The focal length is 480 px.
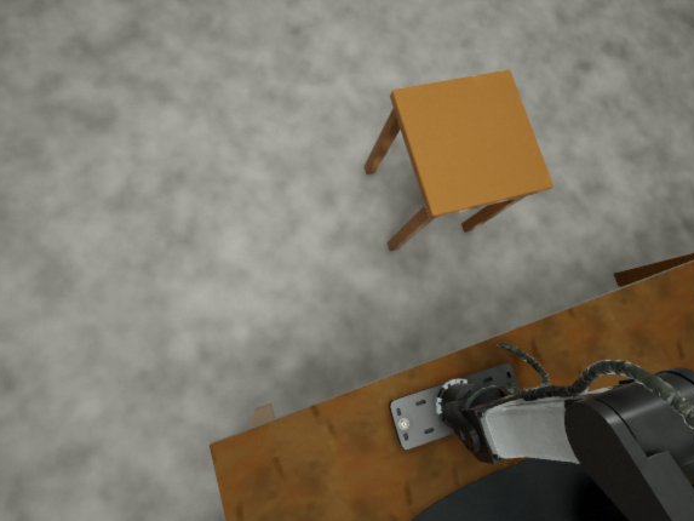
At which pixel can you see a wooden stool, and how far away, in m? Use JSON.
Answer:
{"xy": [472, 159], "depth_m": 1.125}

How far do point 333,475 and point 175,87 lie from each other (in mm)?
1292

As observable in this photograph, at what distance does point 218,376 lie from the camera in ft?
4.43

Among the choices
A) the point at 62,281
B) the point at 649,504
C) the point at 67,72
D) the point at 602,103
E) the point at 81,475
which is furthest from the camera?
the point at 602,103

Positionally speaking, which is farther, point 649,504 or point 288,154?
point 288,154

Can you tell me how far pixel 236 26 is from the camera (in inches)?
62.20

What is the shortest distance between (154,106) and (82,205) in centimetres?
37.1

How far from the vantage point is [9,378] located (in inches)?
49.83

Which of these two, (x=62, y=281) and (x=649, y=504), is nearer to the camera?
(x=649, y=504)

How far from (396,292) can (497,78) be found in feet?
2.19

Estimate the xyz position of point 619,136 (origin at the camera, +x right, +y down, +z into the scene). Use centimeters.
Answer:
(99.8, -45.5, 174.1)

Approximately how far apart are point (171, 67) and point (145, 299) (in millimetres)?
739

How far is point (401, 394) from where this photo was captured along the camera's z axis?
27.73 inches

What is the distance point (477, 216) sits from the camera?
4.738ft

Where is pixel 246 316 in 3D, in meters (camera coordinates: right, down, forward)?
(-0.291, 0.163, 1.395)

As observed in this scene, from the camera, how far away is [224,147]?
148.8 cm

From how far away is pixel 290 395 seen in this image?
137.1 centimetres

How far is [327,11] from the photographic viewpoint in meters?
1.65
